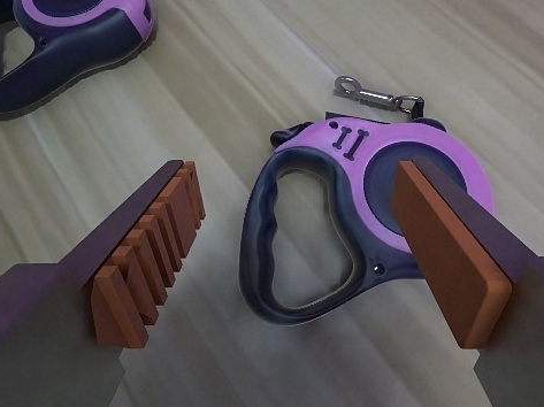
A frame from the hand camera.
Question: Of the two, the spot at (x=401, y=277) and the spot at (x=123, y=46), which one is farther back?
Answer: the spot at (x=123, y=46)

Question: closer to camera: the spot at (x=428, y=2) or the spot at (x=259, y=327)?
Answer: the spot at (x=259, y=327)

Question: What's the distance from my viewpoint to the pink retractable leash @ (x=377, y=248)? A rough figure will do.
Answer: ~5 in

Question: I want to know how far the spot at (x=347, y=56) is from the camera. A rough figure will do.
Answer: ~7 in

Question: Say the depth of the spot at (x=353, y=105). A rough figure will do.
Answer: ~7 in

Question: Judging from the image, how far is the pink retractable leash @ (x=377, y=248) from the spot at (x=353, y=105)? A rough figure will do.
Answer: ~4 in

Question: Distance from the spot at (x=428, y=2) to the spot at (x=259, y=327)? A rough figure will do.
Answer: ~10 in

